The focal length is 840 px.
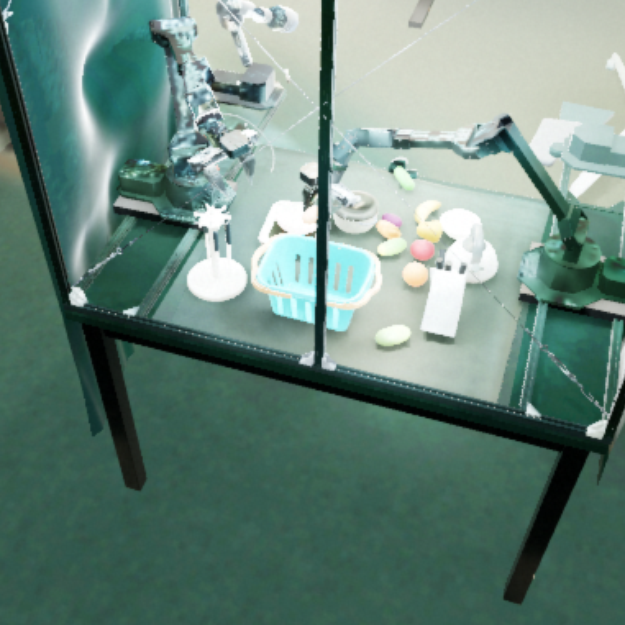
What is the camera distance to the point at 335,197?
197.5cm

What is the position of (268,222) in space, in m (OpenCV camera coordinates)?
(-0.111, -0.225, 2.107)

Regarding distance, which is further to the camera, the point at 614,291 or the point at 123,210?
the point at 123,210

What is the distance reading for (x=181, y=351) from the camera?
1951 millimetres

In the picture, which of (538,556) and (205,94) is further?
(538,556)

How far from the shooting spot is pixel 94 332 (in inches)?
77.93

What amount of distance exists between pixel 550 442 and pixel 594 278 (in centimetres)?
40.9

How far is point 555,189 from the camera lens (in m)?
1.856

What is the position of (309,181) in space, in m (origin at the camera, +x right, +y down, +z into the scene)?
(-0.008, -0.295, 1.903)

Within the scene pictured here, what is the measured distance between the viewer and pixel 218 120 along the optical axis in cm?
172.9

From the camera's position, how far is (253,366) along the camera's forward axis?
1906 millimetres

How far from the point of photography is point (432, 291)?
1.857 meters

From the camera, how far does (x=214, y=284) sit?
6.490 ft

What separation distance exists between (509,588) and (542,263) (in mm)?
873

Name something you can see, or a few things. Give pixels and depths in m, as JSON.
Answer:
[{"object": "white knife block", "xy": [448, 294], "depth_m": 1.850}, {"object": "blue basket", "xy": [289, 243], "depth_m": 1.936}, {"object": "white utensil stand", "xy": [212, 282], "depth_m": 1.982}]

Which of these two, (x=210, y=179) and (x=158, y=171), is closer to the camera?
(x=210, y=179)

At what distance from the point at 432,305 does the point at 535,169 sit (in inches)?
14.11

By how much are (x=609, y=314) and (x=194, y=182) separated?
1.020 m
